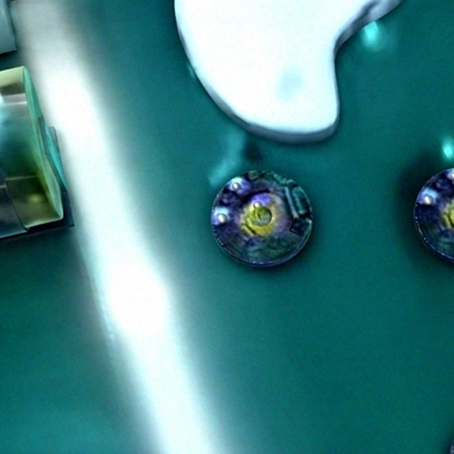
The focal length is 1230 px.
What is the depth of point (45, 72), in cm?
52.4
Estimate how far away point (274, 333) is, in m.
0.478
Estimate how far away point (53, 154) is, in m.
0.478
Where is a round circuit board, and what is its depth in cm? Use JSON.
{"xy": [267, 237], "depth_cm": 48.7}
